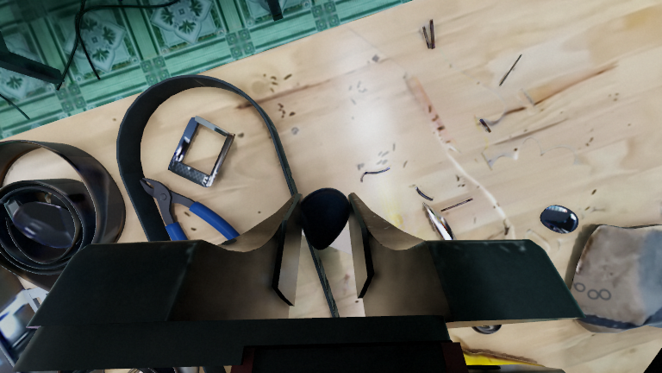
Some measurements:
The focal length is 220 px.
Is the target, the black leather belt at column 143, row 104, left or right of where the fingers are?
left
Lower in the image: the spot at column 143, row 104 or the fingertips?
the fingertips
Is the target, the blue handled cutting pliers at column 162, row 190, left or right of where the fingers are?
left
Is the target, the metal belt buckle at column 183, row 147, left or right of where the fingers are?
left
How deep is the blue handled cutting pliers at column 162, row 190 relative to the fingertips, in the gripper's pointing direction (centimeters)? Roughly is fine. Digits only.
4
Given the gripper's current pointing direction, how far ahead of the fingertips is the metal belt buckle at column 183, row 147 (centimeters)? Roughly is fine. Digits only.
7
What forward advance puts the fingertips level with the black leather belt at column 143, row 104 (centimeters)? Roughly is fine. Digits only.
9
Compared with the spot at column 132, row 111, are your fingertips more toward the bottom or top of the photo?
bottom
